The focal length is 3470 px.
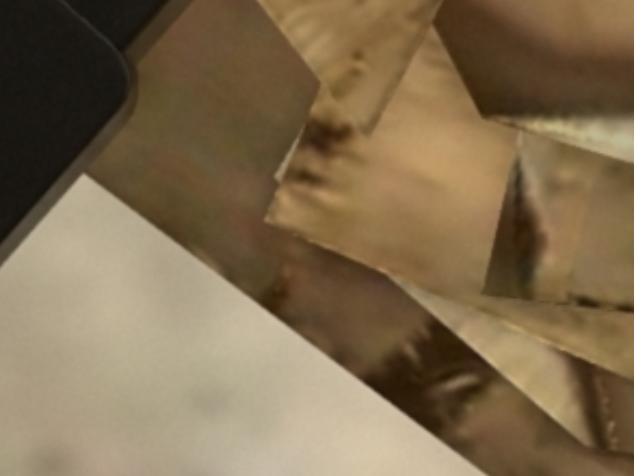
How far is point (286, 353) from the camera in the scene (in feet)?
2.12

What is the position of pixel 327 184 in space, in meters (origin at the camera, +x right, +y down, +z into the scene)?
(0.002, -0.010, 0.671)

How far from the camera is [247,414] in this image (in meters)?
0.65

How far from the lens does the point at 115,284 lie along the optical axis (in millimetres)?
650

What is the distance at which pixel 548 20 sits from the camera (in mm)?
665

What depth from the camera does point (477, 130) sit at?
2.201 feet

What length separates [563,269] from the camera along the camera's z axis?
0.67 metres

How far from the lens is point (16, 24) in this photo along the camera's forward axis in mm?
457

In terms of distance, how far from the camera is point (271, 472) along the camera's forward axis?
0.65 meters

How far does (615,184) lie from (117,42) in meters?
0.23

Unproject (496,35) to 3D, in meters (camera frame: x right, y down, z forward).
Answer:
(0.034, -0.039, 0.666)

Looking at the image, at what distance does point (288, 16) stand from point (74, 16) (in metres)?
0.17

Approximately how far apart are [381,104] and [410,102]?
0.167 ft

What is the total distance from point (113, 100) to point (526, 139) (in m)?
0.22

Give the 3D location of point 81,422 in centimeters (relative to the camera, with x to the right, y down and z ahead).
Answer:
(-4.4, 3.4, 64.9)

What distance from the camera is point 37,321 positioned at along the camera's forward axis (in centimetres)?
65.0

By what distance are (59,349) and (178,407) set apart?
25 millimetres
